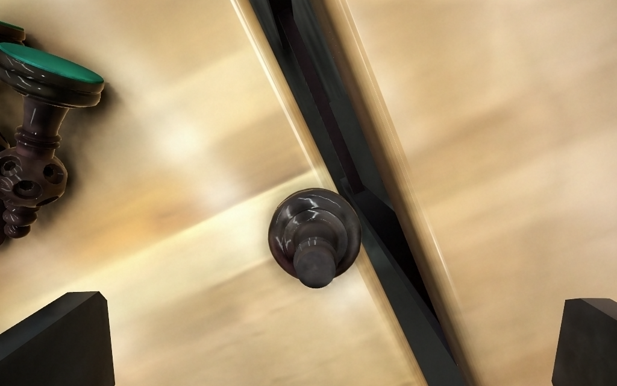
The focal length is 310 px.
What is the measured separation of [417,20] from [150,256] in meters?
0.14

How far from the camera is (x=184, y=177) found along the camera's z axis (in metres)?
0.13

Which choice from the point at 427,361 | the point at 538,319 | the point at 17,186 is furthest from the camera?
the point at 427,361

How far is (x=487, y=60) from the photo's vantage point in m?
0.12

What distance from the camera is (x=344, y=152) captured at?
31.07 inches

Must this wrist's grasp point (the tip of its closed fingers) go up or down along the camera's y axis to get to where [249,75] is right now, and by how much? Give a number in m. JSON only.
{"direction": "up", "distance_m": 0.070}

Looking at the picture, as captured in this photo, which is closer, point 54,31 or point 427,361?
point 54,31

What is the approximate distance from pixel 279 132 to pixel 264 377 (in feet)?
0.36

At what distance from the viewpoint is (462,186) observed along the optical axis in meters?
0.12

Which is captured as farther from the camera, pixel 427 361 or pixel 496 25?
pixel 427 361

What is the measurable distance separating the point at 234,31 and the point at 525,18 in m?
0.11

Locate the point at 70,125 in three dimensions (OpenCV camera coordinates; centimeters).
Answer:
(-9.2, -2.6, 12.2)

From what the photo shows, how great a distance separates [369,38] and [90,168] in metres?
0.12

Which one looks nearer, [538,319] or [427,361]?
[538,319]

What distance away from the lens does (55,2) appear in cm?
11.4

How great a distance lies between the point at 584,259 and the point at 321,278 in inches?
4.61

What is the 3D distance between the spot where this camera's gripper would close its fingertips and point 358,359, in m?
0.09

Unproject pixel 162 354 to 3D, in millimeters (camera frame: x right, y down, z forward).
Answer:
(-65, 72, 140)

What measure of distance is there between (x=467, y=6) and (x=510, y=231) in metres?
0.09

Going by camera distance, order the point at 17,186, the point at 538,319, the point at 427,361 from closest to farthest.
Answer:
the point at 17,186
the point at 538,319
the point at 427,361

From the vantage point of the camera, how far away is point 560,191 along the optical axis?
125 mm

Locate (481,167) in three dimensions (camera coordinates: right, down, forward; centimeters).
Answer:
(6.8, -1.0, 12.4)

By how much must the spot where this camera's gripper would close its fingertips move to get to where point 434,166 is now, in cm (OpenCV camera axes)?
(4.5, -3.6, 5.2)

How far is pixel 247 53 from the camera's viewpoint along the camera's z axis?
0.385 feet

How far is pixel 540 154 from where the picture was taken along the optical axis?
0.12 meters

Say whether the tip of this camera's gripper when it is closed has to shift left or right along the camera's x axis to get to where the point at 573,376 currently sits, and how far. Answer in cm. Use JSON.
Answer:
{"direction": "right", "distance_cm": 4.2}

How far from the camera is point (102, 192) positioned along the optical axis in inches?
5.00
